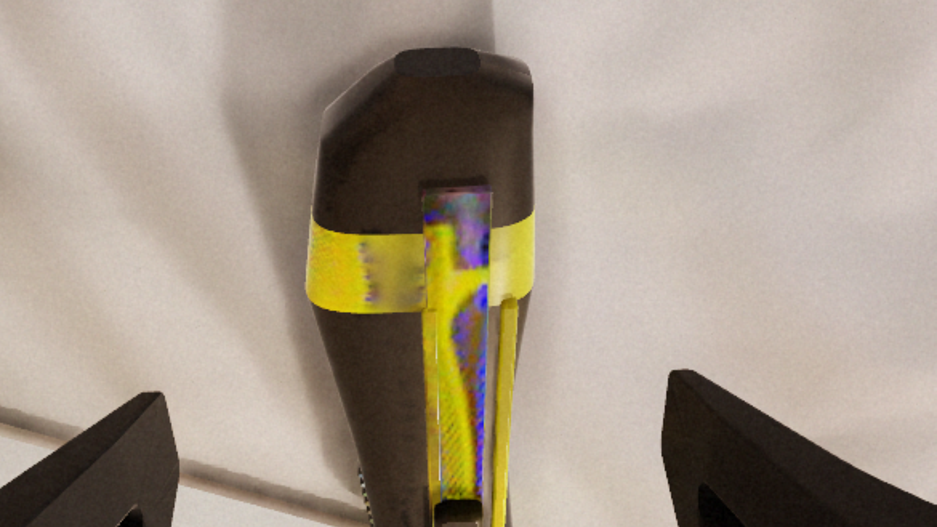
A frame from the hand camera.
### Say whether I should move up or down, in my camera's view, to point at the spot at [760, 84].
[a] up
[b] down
[a]

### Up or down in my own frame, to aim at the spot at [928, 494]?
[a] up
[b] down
[b]

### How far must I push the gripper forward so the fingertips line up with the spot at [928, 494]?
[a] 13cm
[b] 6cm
[b]

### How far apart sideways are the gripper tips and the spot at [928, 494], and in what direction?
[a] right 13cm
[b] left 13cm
[a]

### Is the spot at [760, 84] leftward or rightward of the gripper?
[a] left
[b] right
[b]

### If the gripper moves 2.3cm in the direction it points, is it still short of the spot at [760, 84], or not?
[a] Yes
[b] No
[a]

